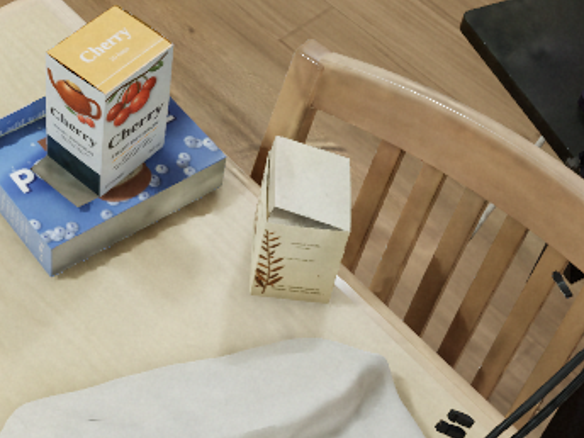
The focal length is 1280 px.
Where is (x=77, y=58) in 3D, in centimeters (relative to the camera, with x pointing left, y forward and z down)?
(17.9, 105.5, -13.3)

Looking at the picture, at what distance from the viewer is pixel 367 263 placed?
84.03 inches

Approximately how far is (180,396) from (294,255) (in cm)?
16.4

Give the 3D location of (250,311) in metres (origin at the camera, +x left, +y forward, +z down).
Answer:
(0.037, 1.145, 0.082)

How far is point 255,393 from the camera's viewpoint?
1.028 meters

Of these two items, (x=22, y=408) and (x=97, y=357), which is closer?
(x=22, y=408)

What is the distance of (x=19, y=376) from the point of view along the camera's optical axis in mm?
1071

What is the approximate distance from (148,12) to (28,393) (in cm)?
145.5

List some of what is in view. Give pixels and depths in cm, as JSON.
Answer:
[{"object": "blue box", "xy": [21, 131], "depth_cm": 117.1}, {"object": "white box", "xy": [94, 90], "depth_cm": 103.9}, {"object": "beige box", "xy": [303, 257], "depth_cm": 110.5}]

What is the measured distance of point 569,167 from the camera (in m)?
1.195

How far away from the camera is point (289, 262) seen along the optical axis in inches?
43.76

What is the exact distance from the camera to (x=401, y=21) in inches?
98.30

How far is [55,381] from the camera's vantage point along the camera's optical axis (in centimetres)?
107.3

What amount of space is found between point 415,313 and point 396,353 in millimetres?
197

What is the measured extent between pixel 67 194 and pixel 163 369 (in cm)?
18.3

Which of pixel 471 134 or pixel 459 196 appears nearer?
pixel 471 134

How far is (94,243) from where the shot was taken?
1.140 meters

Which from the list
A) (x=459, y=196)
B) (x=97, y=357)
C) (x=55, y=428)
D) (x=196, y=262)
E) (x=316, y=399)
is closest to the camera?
(x=55, y=428)
